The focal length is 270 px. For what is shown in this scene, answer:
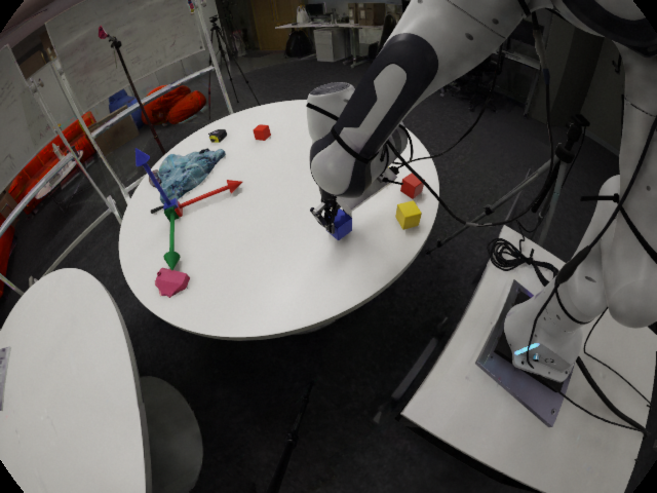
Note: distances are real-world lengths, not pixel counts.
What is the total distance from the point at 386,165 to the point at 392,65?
17.4cm

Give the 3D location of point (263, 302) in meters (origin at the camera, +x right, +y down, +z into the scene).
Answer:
(-0.149, 0.128, 0.597)

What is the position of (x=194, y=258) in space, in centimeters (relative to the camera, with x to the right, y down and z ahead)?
(-37.3, 3.3, 68.8)

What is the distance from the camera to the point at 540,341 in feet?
1.230

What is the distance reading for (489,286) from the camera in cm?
58.2

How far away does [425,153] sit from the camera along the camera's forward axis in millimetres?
892

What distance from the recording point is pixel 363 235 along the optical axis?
689 mm

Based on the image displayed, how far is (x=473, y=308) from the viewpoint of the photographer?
21.80 inches

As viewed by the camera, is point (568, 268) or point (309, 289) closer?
point (568, 268)

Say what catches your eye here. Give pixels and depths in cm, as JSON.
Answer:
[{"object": "light blue cloth", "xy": [172, 172], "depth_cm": 92.7}]

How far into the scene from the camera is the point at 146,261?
69.6cm

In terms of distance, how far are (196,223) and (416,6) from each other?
0.786 metres

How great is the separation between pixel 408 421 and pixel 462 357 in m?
0.447

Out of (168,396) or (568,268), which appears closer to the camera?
(568,268)

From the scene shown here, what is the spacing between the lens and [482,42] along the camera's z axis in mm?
181

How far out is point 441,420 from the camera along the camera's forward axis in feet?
1.377

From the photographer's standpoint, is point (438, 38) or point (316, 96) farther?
point (316, 96)

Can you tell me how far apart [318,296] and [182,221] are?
0.523m
